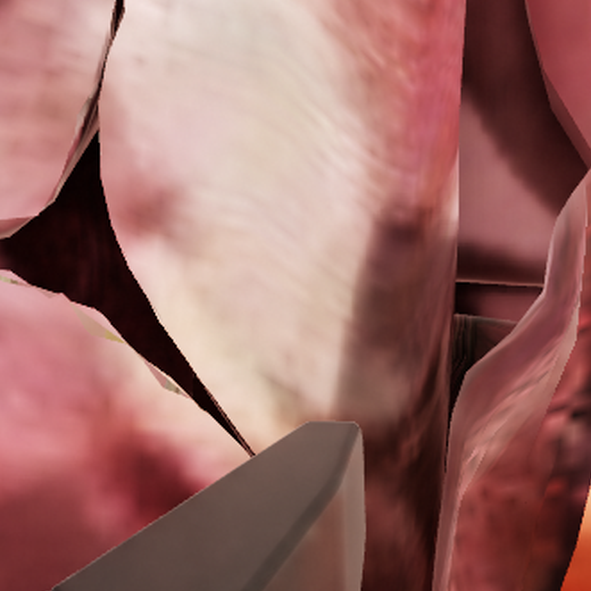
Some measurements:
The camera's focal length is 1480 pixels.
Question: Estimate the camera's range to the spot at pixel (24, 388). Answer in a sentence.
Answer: The distance between the lens and the spot at pixel (24, 388) is 126 mm.

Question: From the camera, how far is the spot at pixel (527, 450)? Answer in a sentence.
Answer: From where the picture was taken, the spot at pixel (527, 450) is about 118 mm away.

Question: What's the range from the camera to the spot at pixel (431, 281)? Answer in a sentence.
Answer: The spot at pixel (431, 281) is at a depth of 162 mm.

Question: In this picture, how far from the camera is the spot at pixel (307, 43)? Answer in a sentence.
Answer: In camera coordinates, the spot at pixel (307, 43) has a depth of 146 mm.

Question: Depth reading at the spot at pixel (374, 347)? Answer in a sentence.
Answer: The distance between the lens and the spot at pixel (374, 347) is 150 mm.

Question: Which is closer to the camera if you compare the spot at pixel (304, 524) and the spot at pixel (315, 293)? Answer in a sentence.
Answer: The nearer to the camera, of the spot at pixel (304, 524) and the spot at pixel (315, 293), is the spot at pixel (304, 524).

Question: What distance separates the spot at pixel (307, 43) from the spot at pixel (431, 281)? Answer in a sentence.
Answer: The 3D distance between the spot at pixel (307, 43) and the spot at pixel (431, 281) comes to 32 mm.

